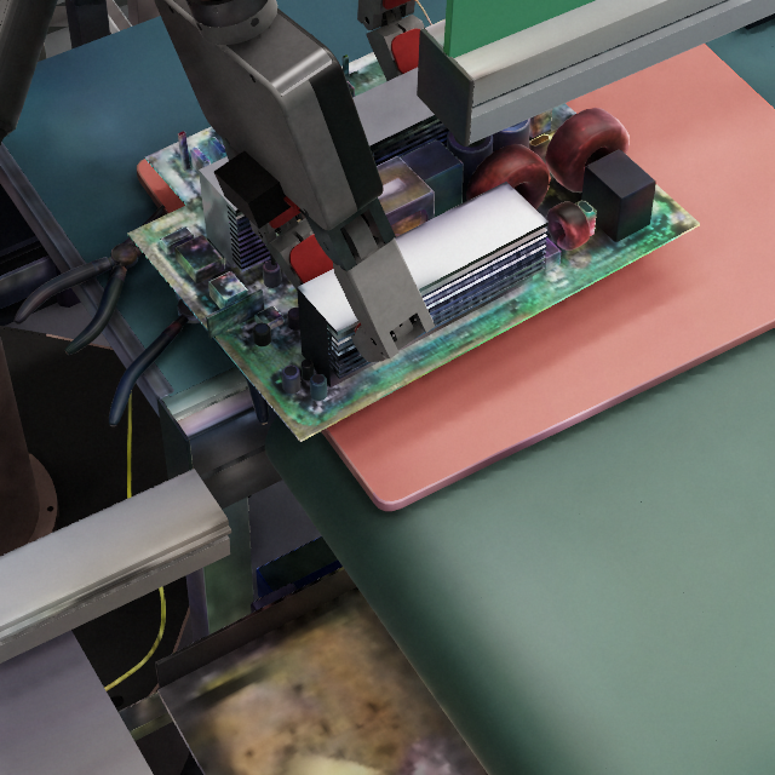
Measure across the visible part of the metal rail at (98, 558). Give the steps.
Physical size ≈ 6.3 cm
Edge pixels: (80, 519), (120, 605)
Apparent size = √((120 − 80)² + (605 − 519)²) = 95 px
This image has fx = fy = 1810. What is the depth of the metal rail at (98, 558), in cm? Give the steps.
Distance from the camera = focal length × physical size / apparent size = 1810 × 6.3 / 95 = 120.0 cm
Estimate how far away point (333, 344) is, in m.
1.18
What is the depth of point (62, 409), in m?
1.86
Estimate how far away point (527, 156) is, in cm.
127.8
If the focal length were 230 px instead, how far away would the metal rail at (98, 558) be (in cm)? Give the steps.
Distance from the camera = focal length × physical size / apparent size = 230 × 6.3 / 95 = 15.3 cm
